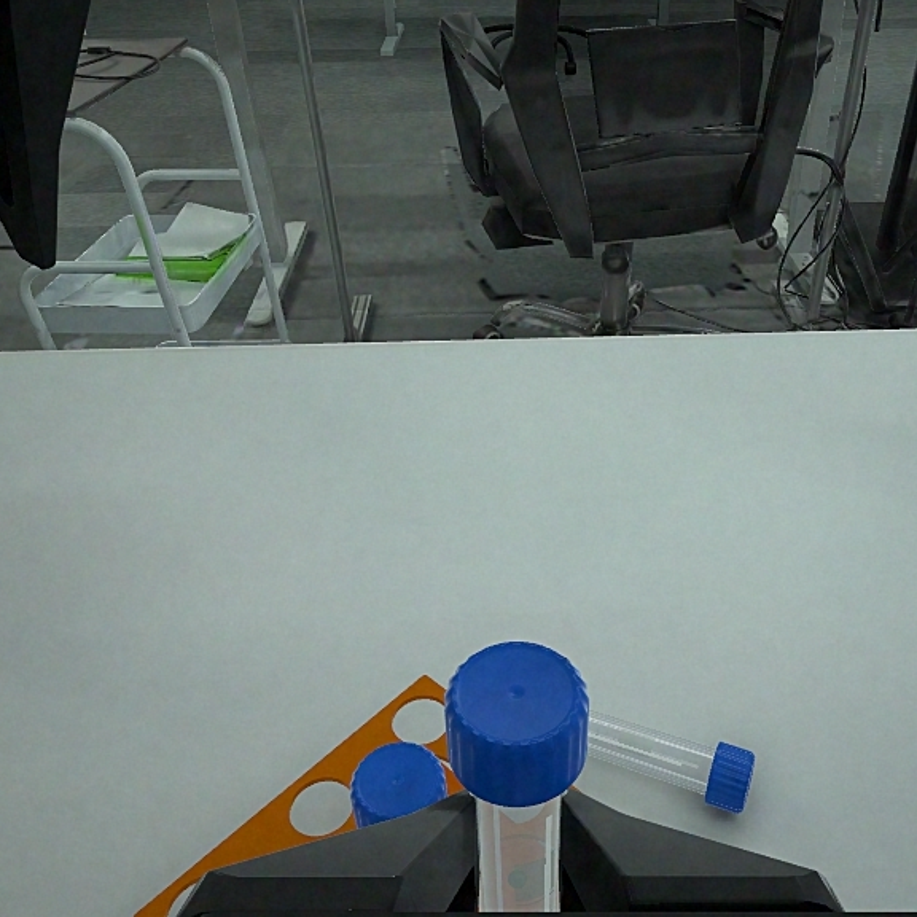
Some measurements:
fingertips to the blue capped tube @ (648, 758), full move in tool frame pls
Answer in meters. right by 0.043 metres, down by 0.058 metres, forward by 0.147 metres
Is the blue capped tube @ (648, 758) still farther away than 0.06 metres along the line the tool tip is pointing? yes
